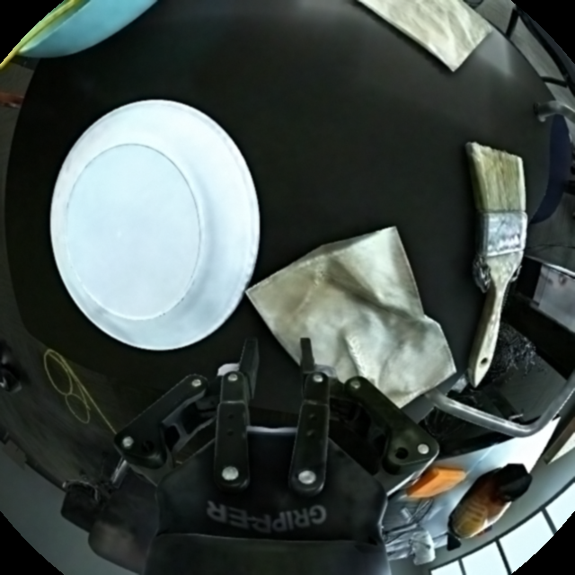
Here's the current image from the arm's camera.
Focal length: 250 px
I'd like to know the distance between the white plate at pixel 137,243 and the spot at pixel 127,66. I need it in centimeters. About 14.2 cm apart.
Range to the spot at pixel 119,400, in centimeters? Roughly 115.1 cm from the viewpoint.
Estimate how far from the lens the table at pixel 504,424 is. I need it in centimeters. Roughly 13.4 cm from the viewpoint.
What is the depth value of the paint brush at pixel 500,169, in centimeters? Maybe 12.2 cm.
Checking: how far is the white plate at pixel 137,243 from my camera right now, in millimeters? Its depth is about 143 mm.
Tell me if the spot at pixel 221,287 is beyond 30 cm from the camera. No
